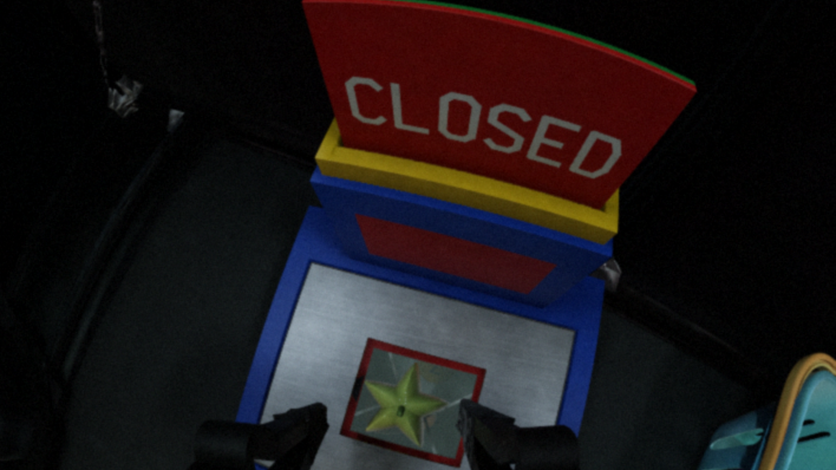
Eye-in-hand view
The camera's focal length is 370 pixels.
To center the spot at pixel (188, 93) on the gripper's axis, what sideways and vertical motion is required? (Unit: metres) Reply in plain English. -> The alignment correction needed for the spot at pixel (188, 93) in the end effector's frame is 0.247m left and 0.268m up.
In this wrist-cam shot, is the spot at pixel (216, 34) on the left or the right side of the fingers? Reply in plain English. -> Relative to the end effector, the spot at pixel (216, 34) falls on the left.
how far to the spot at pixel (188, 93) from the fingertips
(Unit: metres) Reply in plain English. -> The straight-line distance between the gripper tips and the spot at pixel (188, 93) is 0.411m.
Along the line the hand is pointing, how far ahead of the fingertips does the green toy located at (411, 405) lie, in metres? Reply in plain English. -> The fingertips would draw even with the green toy located at (411, 405) after a forward move of 0.006m.
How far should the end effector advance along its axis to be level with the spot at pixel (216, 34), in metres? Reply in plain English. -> The axial distance from the jaws to the spot at pixel (216, 34) is 0.067m.
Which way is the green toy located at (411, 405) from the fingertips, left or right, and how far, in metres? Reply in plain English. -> To line the gripper up with the green toy located at (411, 405), it needs to move 0.009m right.
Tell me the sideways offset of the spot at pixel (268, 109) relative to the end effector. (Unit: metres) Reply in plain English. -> The side-to-side move that centers the gripper on the spot at pixel (268, 109) is 0.122m left.
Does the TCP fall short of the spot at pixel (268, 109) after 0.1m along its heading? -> Yes.
